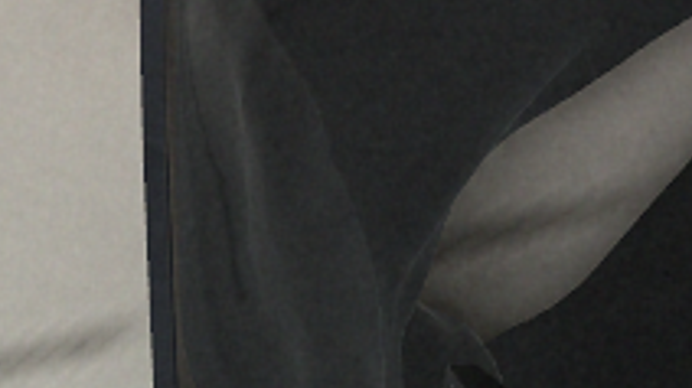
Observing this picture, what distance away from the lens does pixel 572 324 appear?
0.39 m

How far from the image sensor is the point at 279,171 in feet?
0.71

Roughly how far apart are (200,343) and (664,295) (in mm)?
236

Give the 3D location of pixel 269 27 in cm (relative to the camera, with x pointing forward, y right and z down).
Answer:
(23.7, -1.6, -3.4)

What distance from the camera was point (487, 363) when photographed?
37.2 cm

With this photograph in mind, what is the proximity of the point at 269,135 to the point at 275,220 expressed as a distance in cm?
1.8

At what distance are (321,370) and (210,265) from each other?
0.06m

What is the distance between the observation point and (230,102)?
179 mm

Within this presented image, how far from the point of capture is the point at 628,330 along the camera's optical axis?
365mm

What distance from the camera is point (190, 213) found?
0.15m

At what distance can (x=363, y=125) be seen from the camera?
0.26 m

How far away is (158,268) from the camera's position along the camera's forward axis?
5.63 inches

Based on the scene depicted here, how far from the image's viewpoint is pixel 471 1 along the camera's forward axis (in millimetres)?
281

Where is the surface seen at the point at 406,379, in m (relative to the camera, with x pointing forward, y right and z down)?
(0.343, 0.017, 0.054)

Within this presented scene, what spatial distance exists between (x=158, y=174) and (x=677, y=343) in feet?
0.79

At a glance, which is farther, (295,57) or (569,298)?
(569,298)

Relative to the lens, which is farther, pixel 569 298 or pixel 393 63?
pixel 569 298

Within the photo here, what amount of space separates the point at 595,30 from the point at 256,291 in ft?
0.60

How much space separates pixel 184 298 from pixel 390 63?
12.7 centimetres

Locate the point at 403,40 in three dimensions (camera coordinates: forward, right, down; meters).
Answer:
(0.265, 0.013, -0.035)
